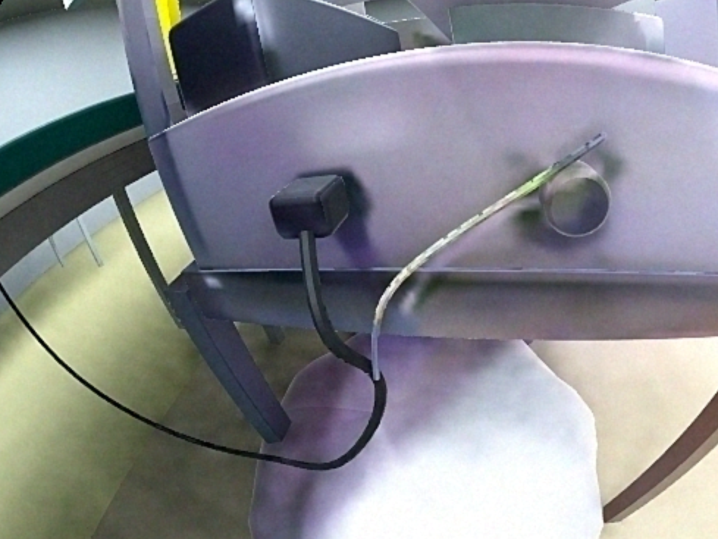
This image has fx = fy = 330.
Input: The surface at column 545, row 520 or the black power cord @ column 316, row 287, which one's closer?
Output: Looks like the black power cord @ column 316, row 287.
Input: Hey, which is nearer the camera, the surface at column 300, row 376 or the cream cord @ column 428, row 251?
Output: The closer one is the cream cord @ column 428, row 251.
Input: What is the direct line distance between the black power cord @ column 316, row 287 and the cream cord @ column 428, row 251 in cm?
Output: Roughly 5.4 cm.
